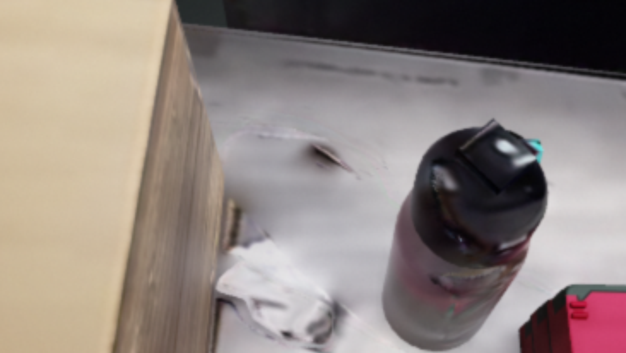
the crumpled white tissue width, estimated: 3.8 centimetres
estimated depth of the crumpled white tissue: 57.9 centimetres
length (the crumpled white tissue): 10.5 centimetres
